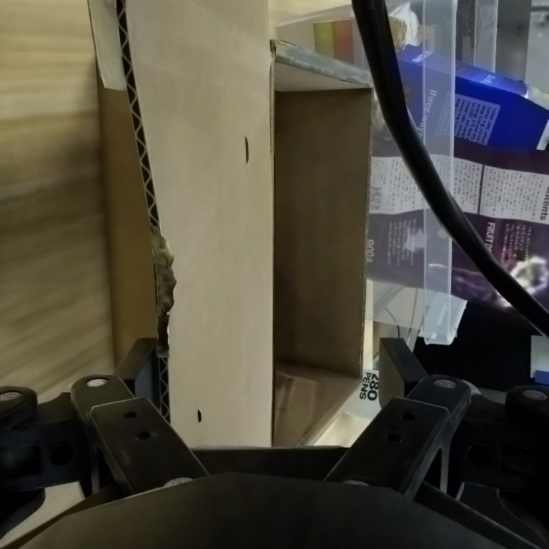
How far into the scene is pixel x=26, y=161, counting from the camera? About 28cm
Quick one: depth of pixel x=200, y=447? About 11cm
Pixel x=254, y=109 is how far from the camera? About 24cm
